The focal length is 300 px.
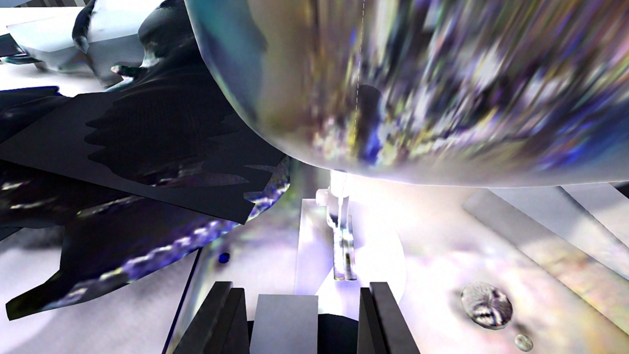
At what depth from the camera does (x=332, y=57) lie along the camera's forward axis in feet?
0.130

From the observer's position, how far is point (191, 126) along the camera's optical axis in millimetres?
148

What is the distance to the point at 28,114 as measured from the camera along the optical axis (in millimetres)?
174

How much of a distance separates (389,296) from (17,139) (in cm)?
18.5

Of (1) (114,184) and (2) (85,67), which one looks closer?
(1) (114,184)

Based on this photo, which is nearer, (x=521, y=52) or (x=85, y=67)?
(x=521, y=52)

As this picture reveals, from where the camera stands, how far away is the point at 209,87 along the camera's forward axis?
0.170 metres

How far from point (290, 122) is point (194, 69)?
15.3 centimetres

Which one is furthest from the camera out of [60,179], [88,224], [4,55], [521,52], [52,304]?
[4,55]

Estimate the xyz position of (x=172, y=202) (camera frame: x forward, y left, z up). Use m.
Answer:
(0.118, 0.055, -0.010)

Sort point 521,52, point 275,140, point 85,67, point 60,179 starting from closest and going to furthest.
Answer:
point 521,52 < point 275,140 < point 60,179 < point 85,67

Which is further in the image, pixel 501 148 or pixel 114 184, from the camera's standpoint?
pixel 114 184

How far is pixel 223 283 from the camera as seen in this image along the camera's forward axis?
0.071 m

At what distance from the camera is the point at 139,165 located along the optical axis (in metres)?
0.132

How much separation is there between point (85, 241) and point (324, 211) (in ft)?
0.312

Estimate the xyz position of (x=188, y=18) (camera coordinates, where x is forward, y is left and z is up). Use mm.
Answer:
(205, 85, 107)

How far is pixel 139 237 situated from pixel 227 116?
0.074 metres

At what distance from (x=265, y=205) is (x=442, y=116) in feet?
0.281

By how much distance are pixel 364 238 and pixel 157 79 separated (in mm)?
148

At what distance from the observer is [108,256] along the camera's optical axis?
4.06 inches

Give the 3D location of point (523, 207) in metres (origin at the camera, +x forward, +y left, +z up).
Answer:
(0.131, -0.090, -0.013)

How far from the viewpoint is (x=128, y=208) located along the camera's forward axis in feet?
0.385

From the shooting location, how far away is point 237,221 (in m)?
0.112
